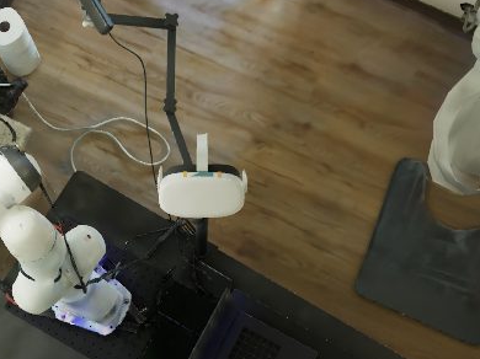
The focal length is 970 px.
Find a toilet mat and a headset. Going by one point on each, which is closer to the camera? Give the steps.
Toilet mat: pixel (470, 276), depth ≈ 359.2 cm
Headset: pixel (186, 196), depth ≈ 203.8 cm
Compare the depths: 203.8 < 359.2
Closer to the camera: headset
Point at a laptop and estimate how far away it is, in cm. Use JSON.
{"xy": [235, 348], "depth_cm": 256.9}
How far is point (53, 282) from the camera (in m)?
2.266
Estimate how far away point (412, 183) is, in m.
3.671
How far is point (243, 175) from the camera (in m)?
2.158
